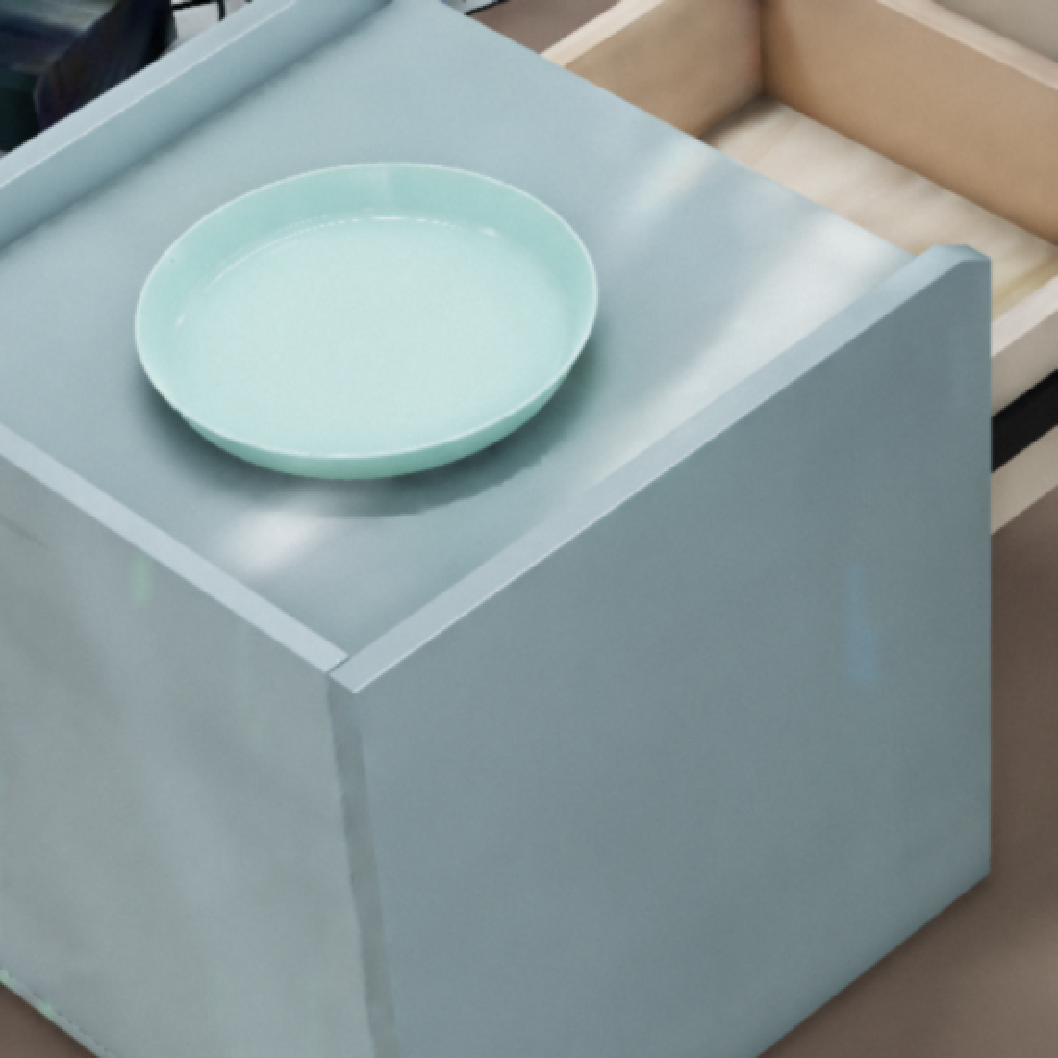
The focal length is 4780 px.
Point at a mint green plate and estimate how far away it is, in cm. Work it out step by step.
Pixel: (422, 274)
Edge pixels: (134, 321), (594, 321)
Size in pixels = 594 - 134 = 460 px
True size ~ 18.4 cm
Depth = focal length * true size / size in pixels = 4780 * 18.4 / 460 = 191.2 cm
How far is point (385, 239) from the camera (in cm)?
196.1
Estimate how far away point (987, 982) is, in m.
2.08
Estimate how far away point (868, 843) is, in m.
2.04
